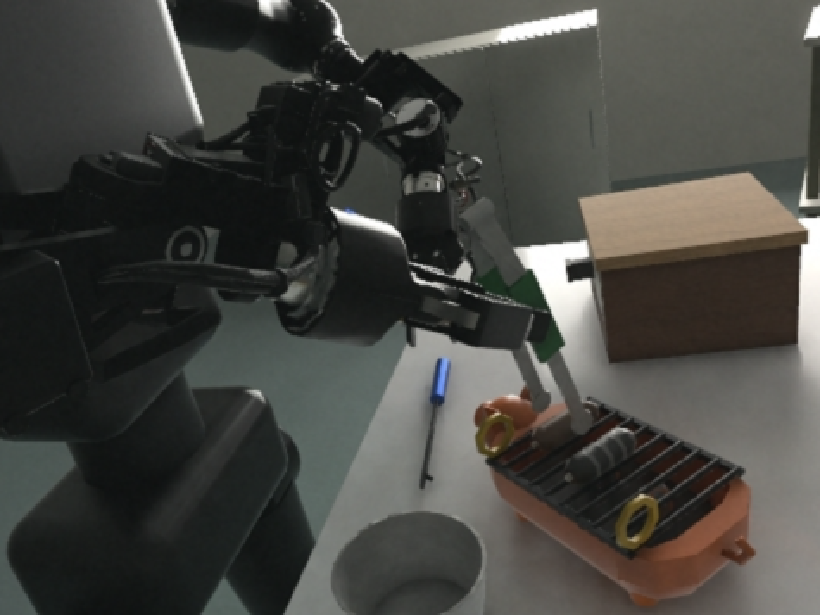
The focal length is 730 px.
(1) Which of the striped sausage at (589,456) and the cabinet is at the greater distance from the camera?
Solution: That would be the cabinet.
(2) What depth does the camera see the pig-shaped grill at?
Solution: It's roughly 59.8 cm from the lens.
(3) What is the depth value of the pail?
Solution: Maybe 56.0 cm.
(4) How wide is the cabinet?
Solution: Around 24.0 cm across.
